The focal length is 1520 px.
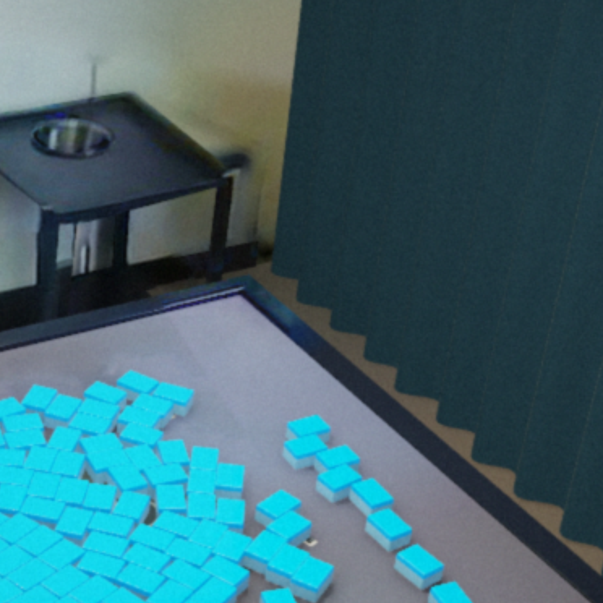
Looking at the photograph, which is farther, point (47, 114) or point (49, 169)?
point (47, 114)

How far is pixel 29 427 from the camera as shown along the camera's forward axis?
2061 mm

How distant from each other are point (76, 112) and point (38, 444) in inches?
62.97

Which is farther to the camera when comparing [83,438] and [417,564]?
[83,438]

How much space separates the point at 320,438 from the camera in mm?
2139

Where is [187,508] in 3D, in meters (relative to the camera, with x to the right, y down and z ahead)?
(-0.148, 0.267, 1.956)

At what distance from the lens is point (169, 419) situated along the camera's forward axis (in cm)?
215.0

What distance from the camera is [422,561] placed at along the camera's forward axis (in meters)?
1.904

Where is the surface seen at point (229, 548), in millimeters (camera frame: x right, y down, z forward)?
(-90, 308, 1884)

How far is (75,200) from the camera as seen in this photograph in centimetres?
312.1

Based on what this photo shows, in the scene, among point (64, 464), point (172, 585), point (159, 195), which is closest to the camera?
point (172, 585)

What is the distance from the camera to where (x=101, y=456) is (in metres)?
2.022

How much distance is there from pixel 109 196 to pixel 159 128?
0.373 meters

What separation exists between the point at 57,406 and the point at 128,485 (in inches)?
7.97

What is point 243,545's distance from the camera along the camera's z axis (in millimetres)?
1893

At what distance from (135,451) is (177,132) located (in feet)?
4.975

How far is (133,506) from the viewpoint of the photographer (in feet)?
6.353
